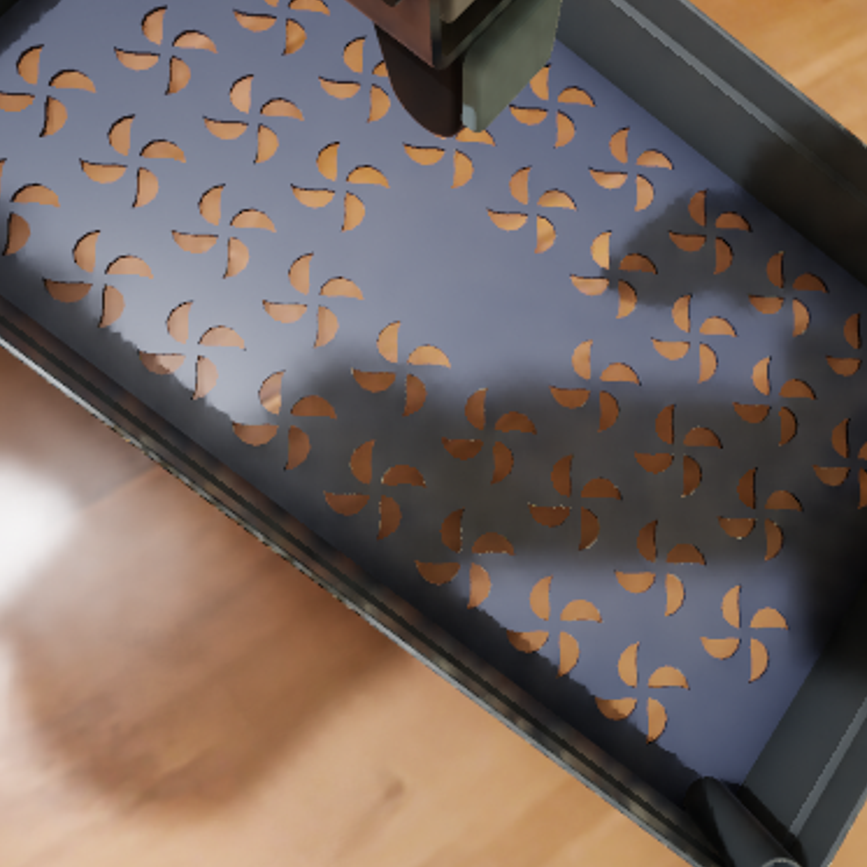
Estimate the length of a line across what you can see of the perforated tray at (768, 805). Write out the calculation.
True size ≈ 20.4 cm
Opposite edges: (283, 557), (697, 8)
Size in pixels = √((697 − 283)² + (557 − 8)²) = 688 px
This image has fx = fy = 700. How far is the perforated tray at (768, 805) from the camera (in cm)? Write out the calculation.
Depth = focal length × true size ÷ size in pixels = 700 × 20.4 ÷ 688 = 20.8 cm
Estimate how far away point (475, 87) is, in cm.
10.6
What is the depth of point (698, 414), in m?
0.242
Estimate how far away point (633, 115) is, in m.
0.253
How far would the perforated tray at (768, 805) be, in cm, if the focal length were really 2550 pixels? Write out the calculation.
Depth = focal length × true size ÷ size in pixels = 2550 × 20.4 ÷ 688 = 75.6 cm
